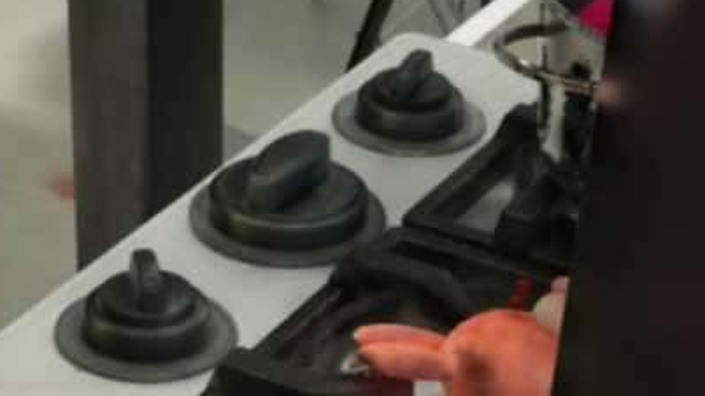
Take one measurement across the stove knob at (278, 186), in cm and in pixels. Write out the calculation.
Real span ≈ 3.4 cm
Edge pixels: (260, 152), (313, 250)
Apparent span = √((313 − 260)² + (250 − 152)²) = 111 px
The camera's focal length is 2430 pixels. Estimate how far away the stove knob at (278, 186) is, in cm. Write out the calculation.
Depth = focal length × real span ÷ apparent span = 2430 × 3.4 ÷ 111 = 74.4 cm
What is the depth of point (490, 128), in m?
0.796
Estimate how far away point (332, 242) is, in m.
0.715
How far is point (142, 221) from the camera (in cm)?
135.5
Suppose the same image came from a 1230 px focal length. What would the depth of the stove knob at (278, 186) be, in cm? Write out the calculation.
Depth = focal length × real span ÷ apparent span = 1230 × 3.4 ÷ 111 = 37.7 cm
